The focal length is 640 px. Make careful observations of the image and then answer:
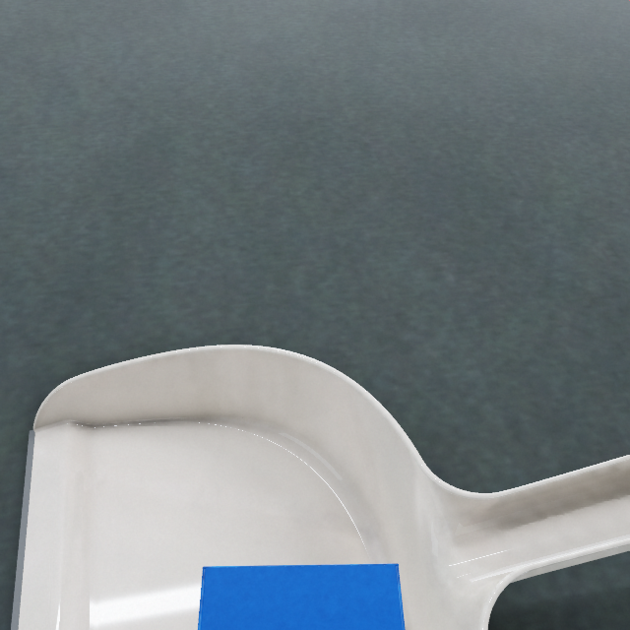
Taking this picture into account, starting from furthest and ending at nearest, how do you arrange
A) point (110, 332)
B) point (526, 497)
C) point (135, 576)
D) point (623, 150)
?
point (623, 150)
point (110, 332)
point (135, 576)
point (526, 497)

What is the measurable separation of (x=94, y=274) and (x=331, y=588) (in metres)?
0.280

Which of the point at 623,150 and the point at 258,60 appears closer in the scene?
the point at 623,150

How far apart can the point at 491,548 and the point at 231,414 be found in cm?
13.5

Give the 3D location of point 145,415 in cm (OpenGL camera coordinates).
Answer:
(-8.2, -4.9, -30.6)

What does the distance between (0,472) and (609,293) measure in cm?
34.4

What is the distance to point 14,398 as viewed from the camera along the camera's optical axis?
314mm

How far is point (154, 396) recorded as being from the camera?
11.73 inches

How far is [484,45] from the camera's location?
0.581 meters

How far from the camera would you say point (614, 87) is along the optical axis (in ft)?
1.785

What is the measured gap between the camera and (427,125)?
0.491 meters

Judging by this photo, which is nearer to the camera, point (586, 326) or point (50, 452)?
point (50, 452)

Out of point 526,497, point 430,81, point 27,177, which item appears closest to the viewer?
point 526,497

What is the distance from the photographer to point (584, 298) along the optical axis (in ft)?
1.241

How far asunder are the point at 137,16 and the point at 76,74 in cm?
11.1

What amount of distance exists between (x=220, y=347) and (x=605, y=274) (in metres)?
0.252

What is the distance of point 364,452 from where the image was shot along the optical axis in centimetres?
26.7

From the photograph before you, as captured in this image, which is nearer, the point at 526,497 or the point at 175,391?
the point at 526,497

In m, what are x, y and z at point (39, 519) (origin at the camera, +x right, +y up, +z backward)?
(-0.118, -0.088, -0.272)

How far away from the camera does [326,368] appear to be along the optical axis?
26.2 cm

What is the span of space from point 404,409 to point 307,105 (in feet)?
0.927

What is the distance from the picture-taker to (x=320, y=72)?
1.757 feet

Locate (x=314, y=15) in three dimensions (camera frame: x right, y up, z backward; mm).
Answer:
(0, 285, -604)
